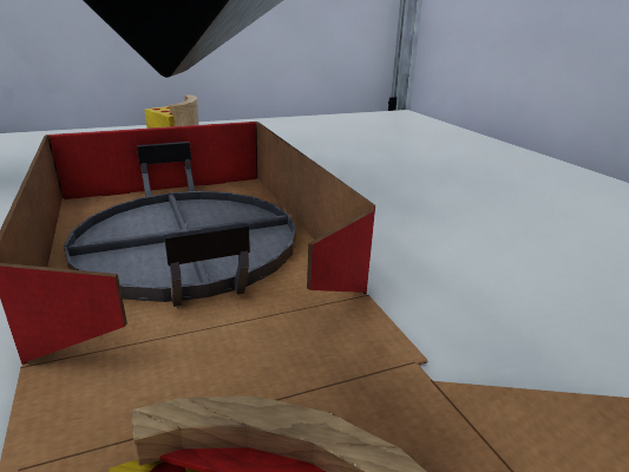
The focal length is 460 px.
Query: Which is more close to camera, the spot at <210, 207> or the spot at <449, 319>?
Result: the spot at <449, 319>
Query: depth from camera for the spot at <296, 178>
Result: 382 millimeters or so.
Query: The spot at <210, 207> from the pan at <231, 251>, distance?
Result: roughly 162 millimeters
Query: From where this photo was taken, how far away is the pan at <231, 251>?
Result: It's roughly 261 millimeters from the lens.
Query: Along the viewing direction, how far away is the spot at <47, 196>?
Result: Approximately 356 millimeters.
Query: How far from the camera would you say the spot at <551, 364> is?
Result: Close to 248 millimeters.
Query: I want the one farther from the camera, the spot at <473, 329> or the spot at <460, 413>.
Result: The spot at <473, 329> is more distant.
